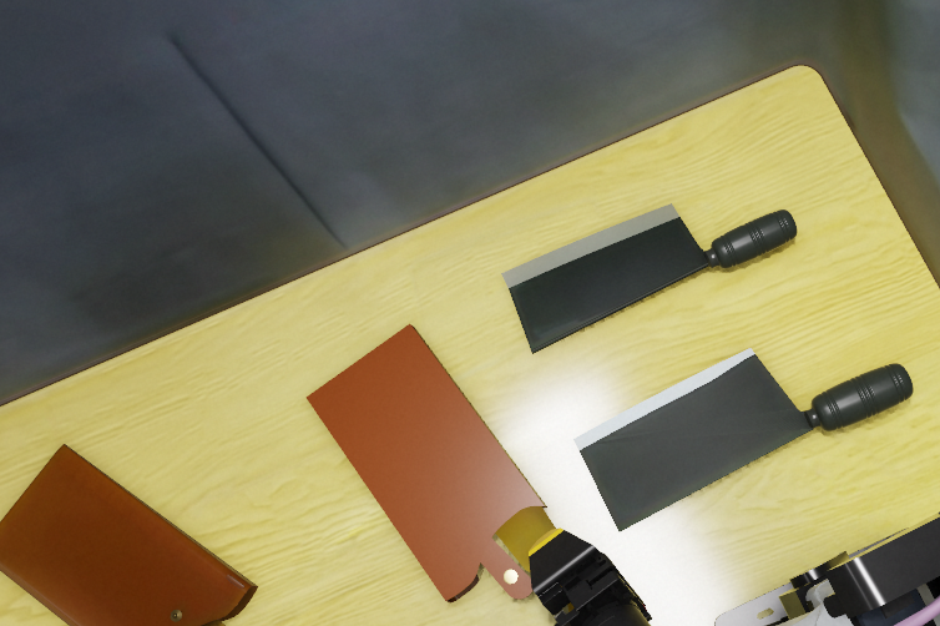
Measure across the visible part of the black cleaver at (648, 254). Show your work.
Physical size ≈ 7.5 cm
Endpoints: (633, 218), (663, 287)
Size in pixels = √((663 - 633)² + (287 - 218)²) = 75 px
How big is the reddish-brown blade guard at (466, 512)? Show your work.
Physical size ≈ 26.8 cm
Endpoints: (359, 360), (527, 597)
Size in pixels = √((527 - 359)² + (597 - 360)²) = 291 px
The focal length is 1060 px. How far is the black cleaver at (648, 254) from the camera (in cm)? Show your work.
Distance = focal length × physical size / size in pixels = 1060 × 7.5 / 75 = 106.0 cm
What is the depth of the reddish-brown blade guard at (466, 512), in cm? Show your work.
Distance = focal length × physical size / size in pixels = 1060 × 26.8 / 291 = 97.6 cm
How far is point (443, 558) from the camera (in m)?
0.924
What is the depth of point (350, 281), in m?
1.011
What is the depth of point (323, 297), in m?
1.007
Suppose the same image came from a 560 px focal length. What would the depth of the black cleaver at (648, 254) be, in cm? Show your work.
Distance = focal length × physical size / size in pixels = 560 × 7.5 / 75 = 56.0 cm
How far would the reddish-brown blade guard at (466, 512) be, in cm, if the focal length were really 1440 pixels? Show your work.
Distance = focal length × physical size / size in pixels = 1440 × 26.8 / 291 = 132.6 cm
